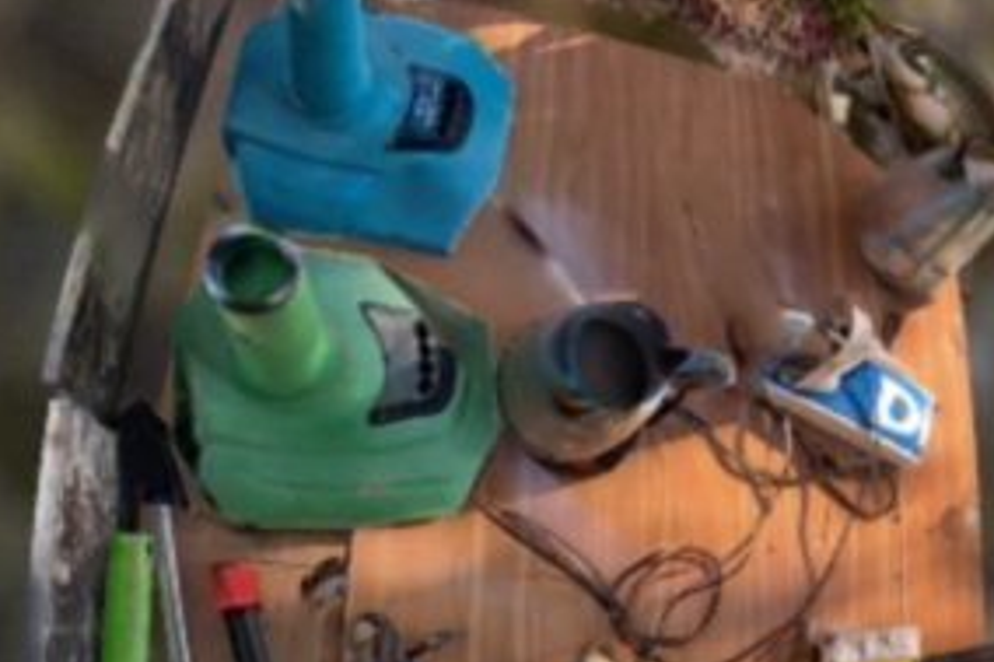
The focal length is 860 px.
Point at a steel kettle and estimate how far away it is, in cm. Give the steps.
Pixel: (582, 408)
Edge pixels: (574, 306), (635, 430)
Apparent size = sqrt((635 - 574)^2 + (430 - 306)^2) = 138 px
Physical size ≈ 14.2 cm
Distance from the camera = focal length * physical size / apparent size = 860 * 14.2 / 138 = 88.5 cm
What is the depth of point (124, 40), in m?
1.47
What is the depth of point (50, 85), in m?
1.40
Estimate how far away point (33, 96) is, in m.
1.39
